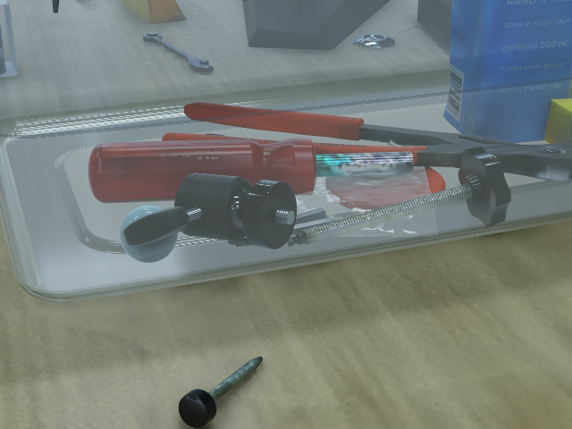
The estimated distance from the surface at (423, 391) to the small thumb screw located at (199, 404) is 8.1 cm.
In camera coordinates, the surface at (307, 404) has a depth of 34.7 cm.
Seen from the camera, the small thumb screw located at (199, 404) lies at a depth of 32.8 cm.
